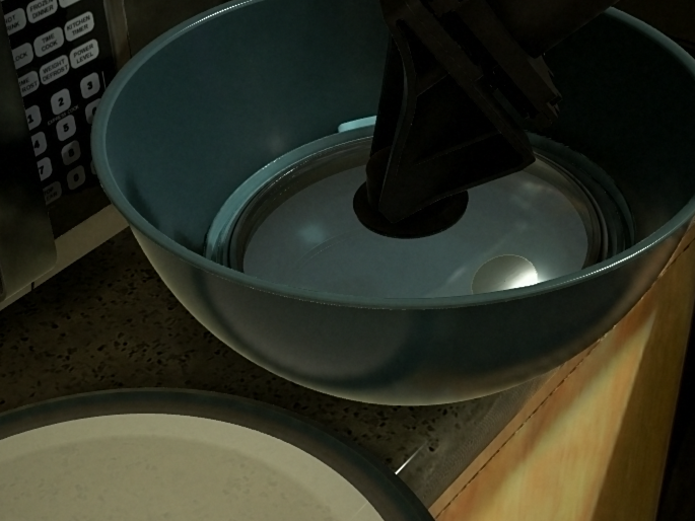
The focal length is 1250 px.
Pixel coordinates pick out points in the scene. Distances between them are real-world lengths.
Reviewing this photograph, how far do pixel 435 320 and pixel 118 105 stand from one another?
21.5 cm

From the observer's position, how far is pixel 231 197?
67.8 centimetres

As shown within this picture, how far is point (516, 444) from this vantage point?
76.2 centimetres

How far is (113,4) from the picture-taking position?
621 millimetres

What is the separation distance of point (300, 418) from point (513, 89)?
181 mm

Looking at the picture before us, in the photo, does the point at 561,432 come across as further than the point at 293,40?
Yes

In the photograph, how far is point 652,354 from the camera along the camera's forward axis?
0.921 metres

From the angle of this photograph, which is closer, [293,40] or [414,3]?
[414,3]

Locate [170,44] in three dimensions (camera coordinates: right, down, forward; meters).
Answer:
(-0.092, -0.113, 0.655)

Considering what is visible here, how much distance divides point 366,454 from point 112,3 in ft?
0.832

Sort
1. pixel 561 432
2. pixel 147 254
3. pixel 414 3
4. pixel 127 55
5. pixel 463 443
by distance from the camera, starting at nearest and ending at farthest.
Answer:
1. pixel 414 3
2. pixel 147 254
3. pixel 463 443
4. pixel 127 55
5. pixel 561 432

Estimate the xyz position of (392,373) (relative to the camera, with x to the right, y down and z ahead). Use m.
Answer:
(0.019, 0.047, 0.520)

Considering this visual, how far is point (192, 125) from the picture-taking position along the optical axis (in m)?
0.673

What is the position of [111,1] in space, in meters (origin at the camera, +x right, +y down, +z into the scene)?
(-0.116, -0.127, 0.618)

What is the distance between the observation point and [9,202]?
561 millimetres

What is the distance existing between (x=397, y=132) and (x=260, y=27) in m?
0.162

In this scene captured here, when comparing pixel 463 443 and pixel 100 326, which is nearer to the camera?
pixel 463 443

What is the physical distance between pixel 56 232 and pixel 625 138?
301 millimetres

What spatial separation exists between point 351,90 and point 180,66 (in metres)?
0.110

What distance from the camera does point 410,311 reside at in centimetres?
48.4

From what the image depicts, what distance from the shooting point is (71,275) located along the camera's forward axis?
70.2cm

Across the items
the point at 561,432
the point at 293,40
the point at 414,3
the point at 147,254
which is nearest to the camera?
the point at 414,3

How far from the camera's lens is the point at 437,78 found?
1.763 ft
